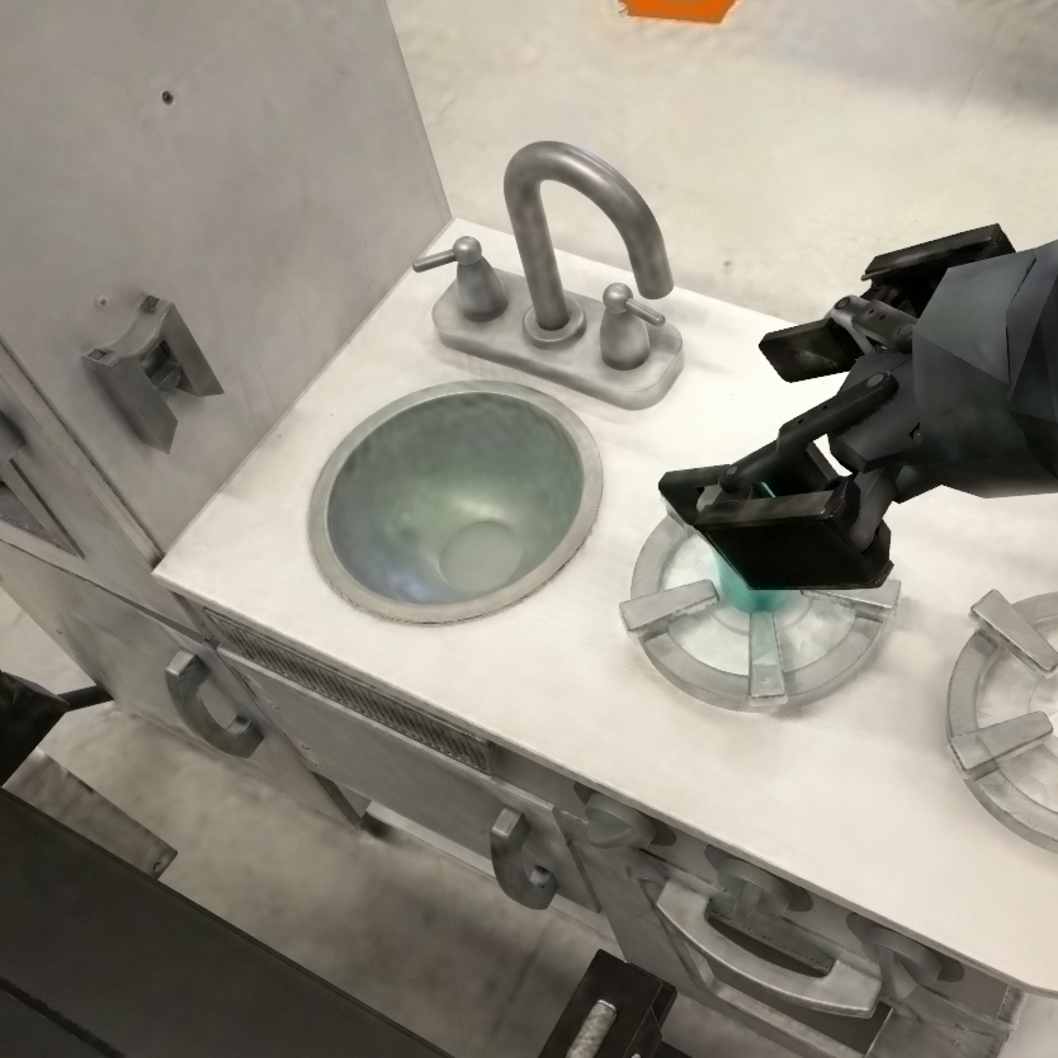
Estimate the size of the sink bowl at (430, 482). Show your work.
Real span ≈ 16.3 cm
Opposite edges: (321, 568), (591, 433)
Span in pixels = √((591 − 321)² + (568 − 433)²) = 302 px
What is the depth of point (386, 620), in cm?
67.6
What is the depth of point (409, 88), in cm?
77.6
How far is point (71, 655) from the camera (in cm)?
102.9
